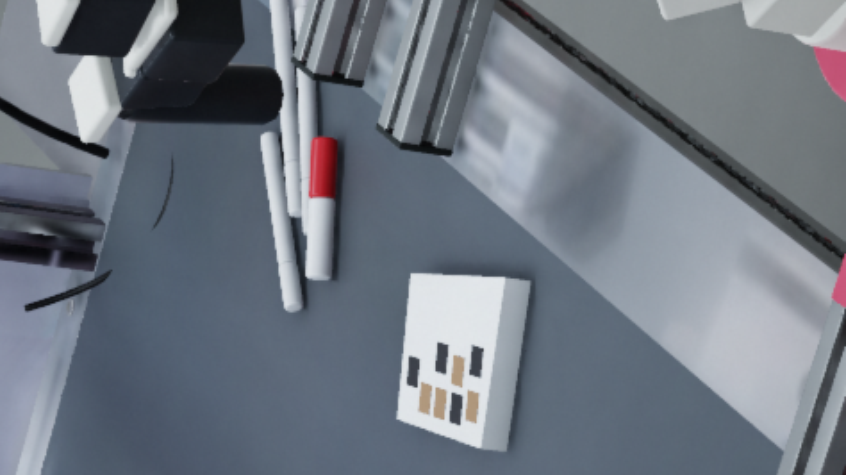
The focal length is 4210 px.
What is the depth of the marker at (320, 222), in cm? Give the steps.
Physical size ≈ 7.4 cm
Edge pixels: (318, 280), (324, 137)
Apparent size = sqrt((324 - 318)^2 + (280 - 137)^2) = 143 px
Distance = focal length * physical size / apparent size = 4210 * 7.4 / 143 = 217.9 cm
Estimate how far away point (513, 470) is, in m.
1.974
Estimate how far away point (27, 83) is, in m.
2.581
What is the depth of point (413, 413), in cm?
203.8
